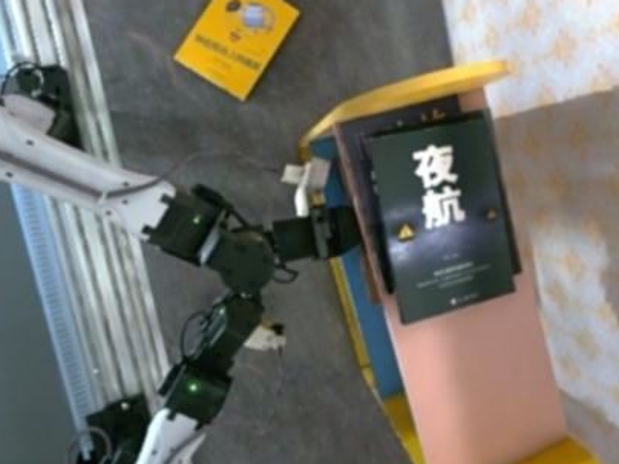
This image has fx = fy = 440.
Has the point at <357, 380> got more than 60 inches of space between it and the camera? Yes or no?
No
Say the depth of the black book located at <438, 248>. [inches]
19
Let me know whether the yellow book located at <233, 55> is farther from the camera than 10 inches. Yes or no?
Yes
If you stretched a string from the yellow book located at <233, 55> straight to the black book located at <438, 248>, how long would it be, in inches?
23
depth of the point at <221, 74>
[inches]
33
